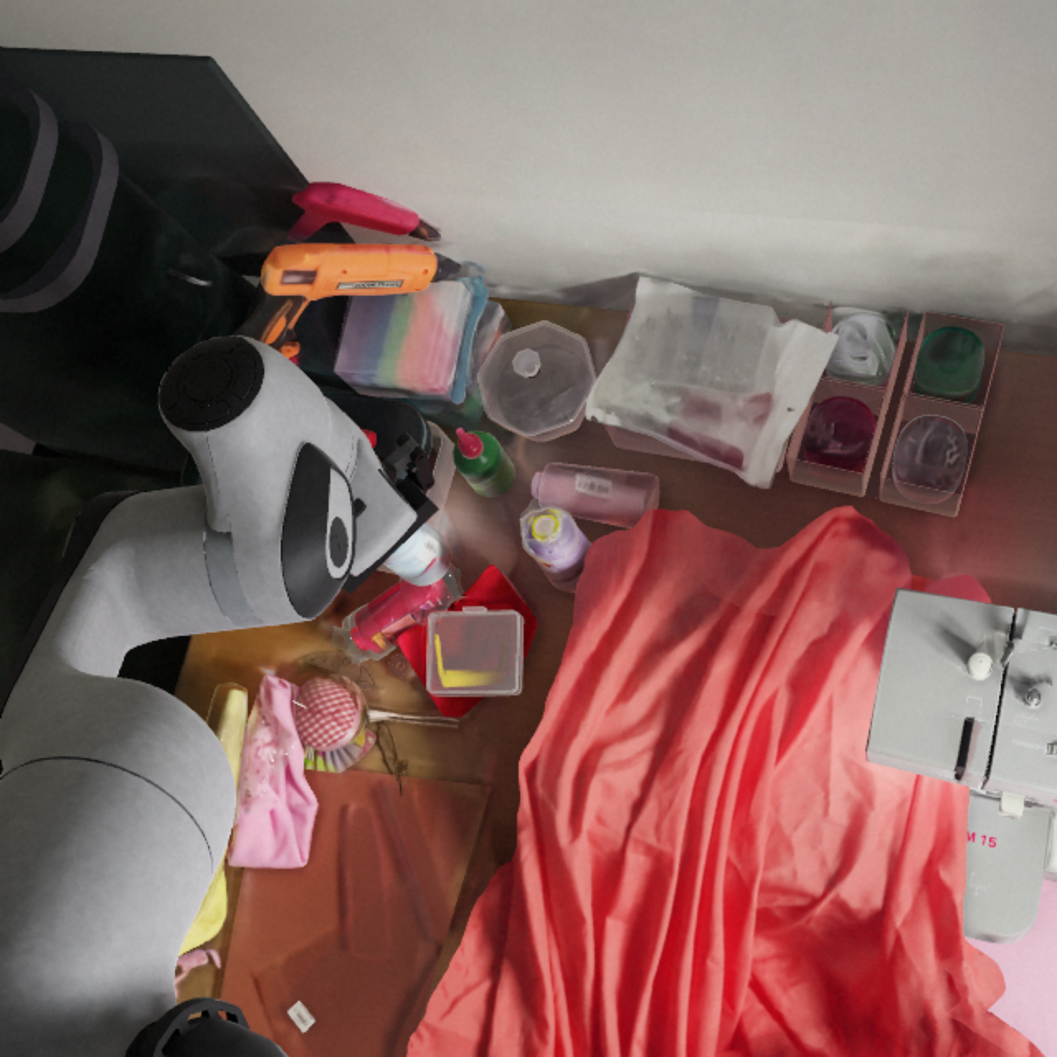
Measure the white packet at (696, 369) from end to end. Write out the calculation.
True size ≈ 18.3 cm
Opposite edges: (621, 339), (802, 413)
Size in the image = √((802 − 621)² + (413 − 339)²) = 196 px
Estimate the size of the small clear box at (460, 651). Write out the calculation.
True size ≈ 9.3 cm
Opposite edges: (426, 651), (523, 651)
Size in the image = 523 − 426 = 97 px
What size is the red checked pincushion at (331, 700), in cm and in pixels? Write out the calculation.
True size ≈ 7.5 cm
Opposite edges: (331, 673), (331, 751)
Size in the image = 751 − 673 = 78 px
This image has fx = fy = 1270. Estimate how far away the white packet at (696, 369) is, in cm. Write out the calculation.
Depth = focal length × true size / size in the image = 1270 × 18.3 / 196 = 118.6 cm
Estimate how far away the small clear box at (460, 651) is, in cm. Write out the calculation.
Depth = focal length × true size / size in the image = 1270 × 9.3 / 97 = 121.8 cm
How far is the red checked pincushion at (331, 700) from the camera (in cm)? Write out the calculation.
Depth = focal length × true size / size in the image = 1270 × 7.5 / 78 = 122.1 cm
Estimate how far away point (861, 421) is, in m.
1.157
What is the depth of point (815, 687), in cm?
103.4
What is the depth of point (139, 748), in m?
0.580
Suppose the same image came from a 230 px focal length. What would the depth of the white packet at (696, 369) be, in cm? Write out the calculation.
Depth = focal length × true size / size in the image = 230 × 18.3 / 196 = 21.5 cm
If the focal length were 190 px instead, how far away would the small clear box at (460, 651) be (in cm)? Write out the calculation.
Depth = focal length × true size / size in the image = 190 × 9.3 / 97 = 18.2 cm
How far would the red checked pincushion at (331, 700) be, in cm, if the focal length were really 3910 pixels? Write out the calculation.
Depth = focal length × true size / size in the image = 3910 × 7.5 / 78 = 376.0 cm
